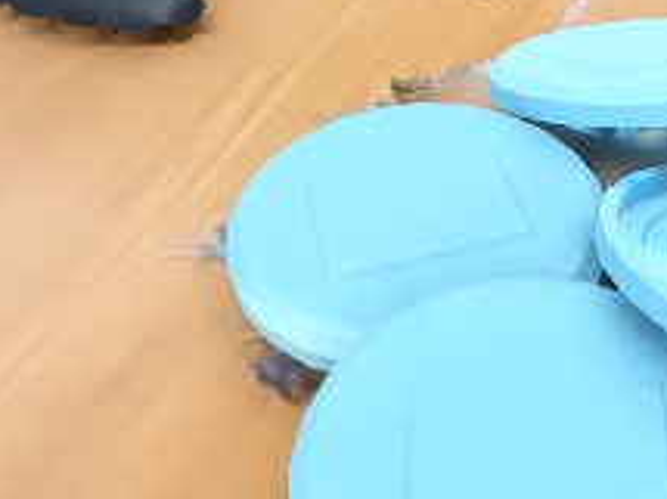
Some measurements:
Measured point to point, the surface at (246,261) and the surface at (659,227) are 9.3 cm apart.
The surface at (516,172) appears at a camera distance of 22.2 cm.
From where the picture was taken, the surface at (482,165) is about 22.4 cm away.
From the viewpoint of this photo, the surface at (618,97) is 21.5 cm away.
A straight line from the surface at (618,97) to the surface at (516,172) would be 3.0 cm long.
